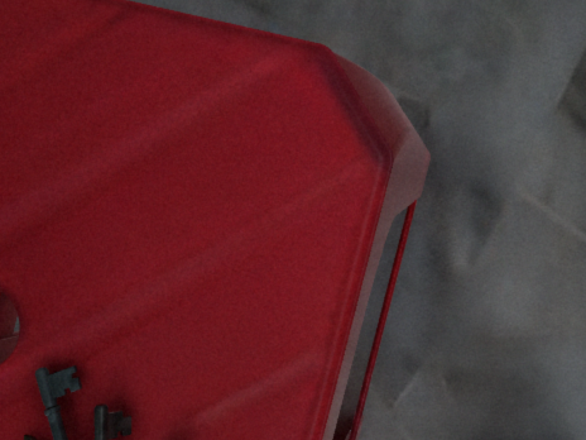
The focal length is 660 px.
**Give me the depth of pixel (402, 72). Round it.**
I'd estimate 67 cm.

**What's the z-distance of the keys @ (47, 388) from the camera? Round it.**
It's roughly 24 cm from the lens.

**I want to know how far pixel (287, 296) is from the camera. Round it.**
Its depth is about 24 cm.

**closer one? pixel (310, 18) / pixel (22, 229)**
It looks like pixel (22, 229) is nearer.

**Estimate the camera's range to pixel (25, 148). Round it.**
It's 25 cm away.

